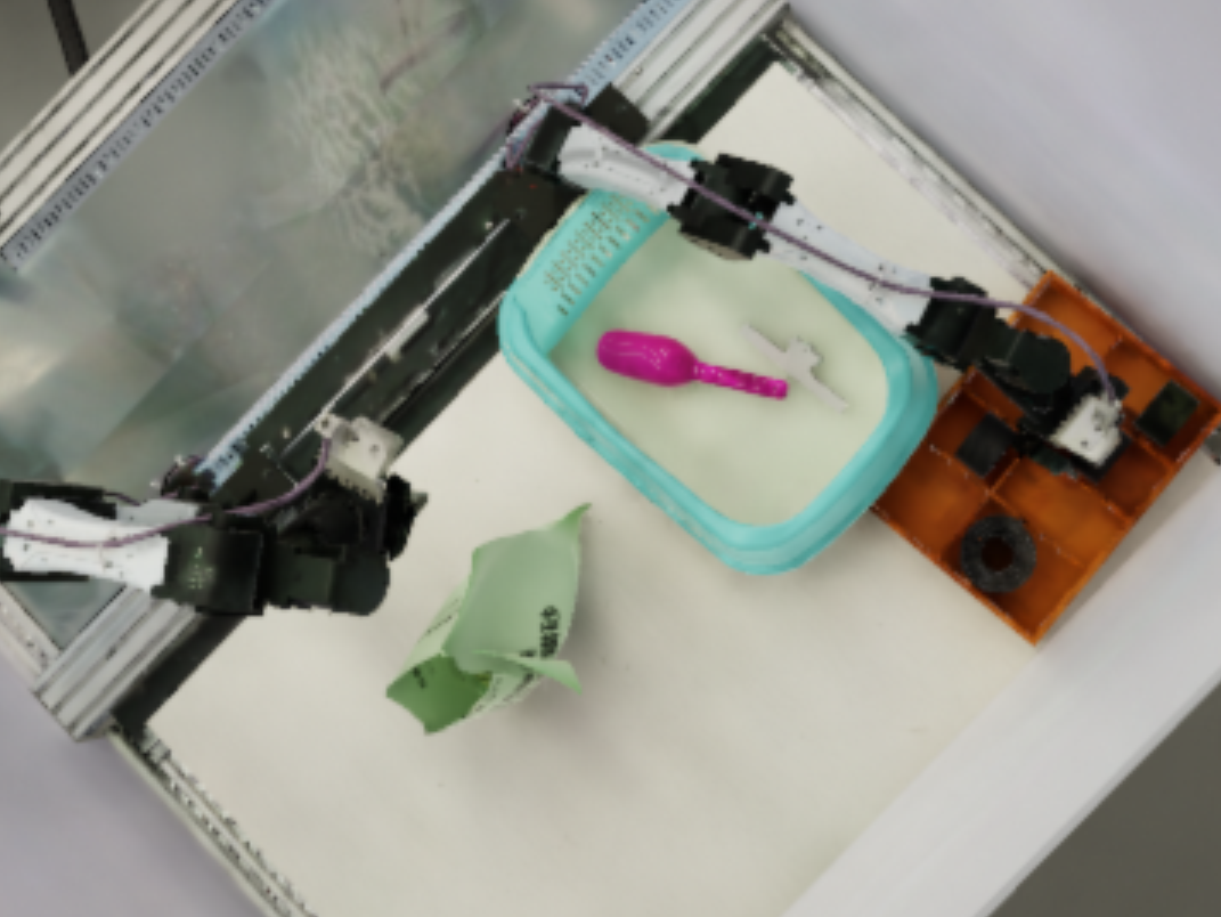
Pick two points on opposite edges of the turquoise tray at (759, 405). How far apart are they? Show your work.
Real size: about 47.8 cm
Edge pixels: (551, 231), (874, 501)
Size in pixels = sqrt((874 - 551)^2 + (501 - 231)^2) = 421 px
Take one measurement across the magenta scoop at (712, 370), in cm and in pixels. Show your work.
Real size: about 23.0 cm
Edge pixels: (598, 348), (789, 386)
Size in pixels = sqrt((789 - 598)^2 + (386 - 348)^2) = 195 px
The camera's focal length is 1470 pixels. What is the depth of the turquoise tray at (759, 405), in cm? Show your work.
Distance = focal length * real size / size in pixels = 1470 * 47.8 / 421 = 166.9 cm
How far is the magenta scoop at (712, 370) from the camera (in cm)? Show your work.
Distance = focal length * real size / size in pixels = 1470 * 23.0 / 195 = 173.4 cm
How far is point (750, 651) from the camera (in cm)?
170.0
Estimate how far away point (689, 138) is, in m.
1.774
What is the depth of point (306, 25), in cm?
182.3
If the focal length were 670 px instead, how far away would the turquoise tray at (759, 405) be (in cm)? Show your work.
Distance = focal length * real size / size in pixels = 670 * 47.8 / 421 = 76.1 cm
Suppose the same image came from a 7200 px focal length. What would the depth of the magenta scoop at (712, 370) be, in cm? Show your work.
Distance = focal length * real size / size in pixels = 7200 * 23.0 / 195 = 849.2 cm
